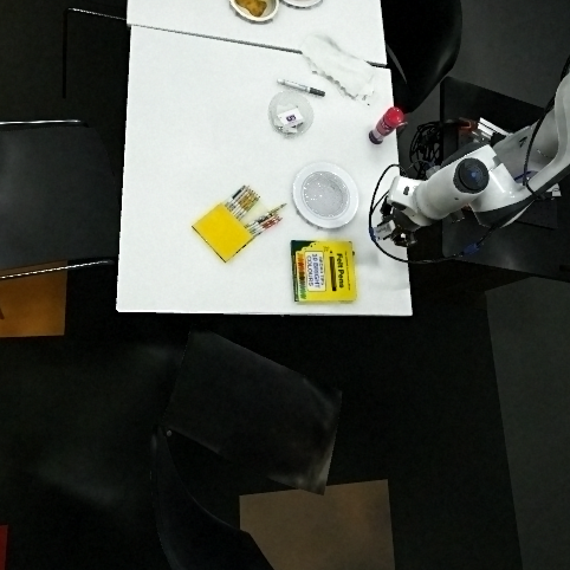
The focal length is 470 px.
(1) depth from camera for the white plate seen at (310, 169)
Measure in centimeters.
Solution: 128
(2) What's the depth of the clear glass bowl seen at (276, 101) in this frame (centimeters)?
Solution: 127
(3) The point at (225, 52) and the point at (131, 252): which is further from the camera?
Solution: point at (225, 52)
(4) From where this photo was taken, how far away is the point at (257, 187) (centimeters)?
Solution: 124
(5) Estimate how far from the lens the white paper seen at (348, 75) is. Measure in centimeters.
Solution: 139
